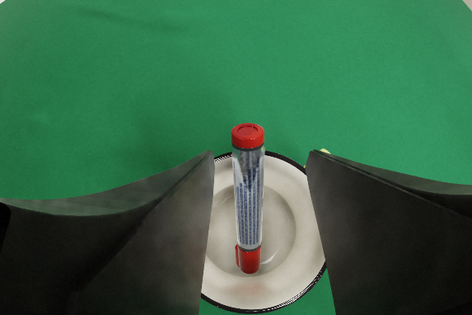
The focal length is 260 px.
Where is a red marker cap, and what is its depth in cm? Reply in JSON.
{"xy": [252, 265], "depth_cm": 17.8}
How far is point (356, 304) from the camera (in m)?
0.055
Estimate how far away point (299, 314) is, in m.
0.187
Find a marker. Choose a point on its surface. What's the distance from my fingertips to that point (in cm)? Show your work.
Where the fingertips would meet: at (261, 158), depth ≈ 10.7 cm
Marker: at (245, 153), depth ≈ 12.8 cm
Ahead = object depth - fingertip depth = 12.8 - 10.7 = 2.1 cm
Right of the fingertips ≈ -0.6 cm
Down from the fingertips ≈ 0.0 cm
Distance = √(ahead² + right² + down²) = √(2.1² + (-0.6)² + 0.0²) = 2.2 cm
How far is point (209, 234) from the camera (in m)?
0.209
